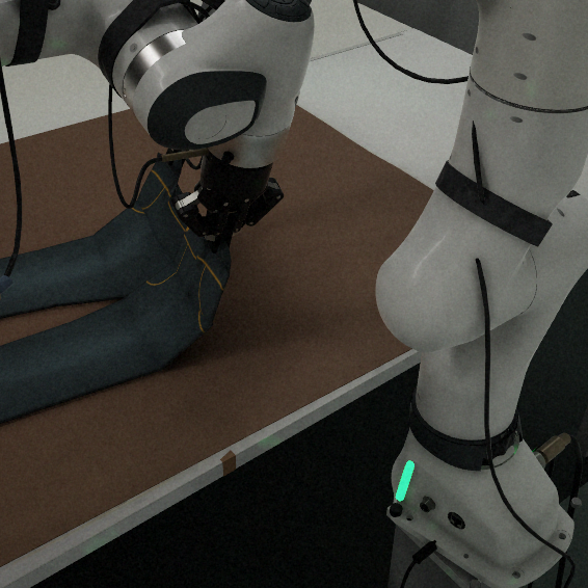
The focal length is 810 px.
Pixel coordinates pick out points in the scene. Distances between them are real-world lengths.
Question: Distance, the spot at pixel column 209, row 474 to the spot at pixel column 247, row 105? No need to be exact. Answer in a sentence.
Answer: The direct distance between the spot at pixel column 209, row 474 and the spot at pixel column 247, row 105 works out to 16 inches.

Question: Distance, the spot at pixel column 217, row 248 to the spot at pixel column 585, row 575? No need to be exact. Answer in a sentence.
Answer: The direct distance between the spot at pixel column 217, row 248 and the spot at pixel column 585, row 575 works out to 45 inches.

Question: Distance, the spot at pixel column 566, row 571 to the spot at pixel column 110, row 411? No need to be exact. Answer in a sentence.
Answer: The direct distance between the spot at pixel column 566, row 571 and the spot at pixel column 110, row 411 works out to 44 inches.

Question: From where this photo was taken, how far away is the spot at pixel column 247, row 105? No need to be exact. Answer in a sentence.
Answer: The camera sees the spot at pixel column 247, row 105 at a depth of 28 inches.

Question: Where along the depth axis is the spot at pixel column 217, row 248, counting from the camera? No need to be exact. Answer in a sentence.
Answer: The distance between the lens and the spot at pixel column 217, row 248 is 39 inches.

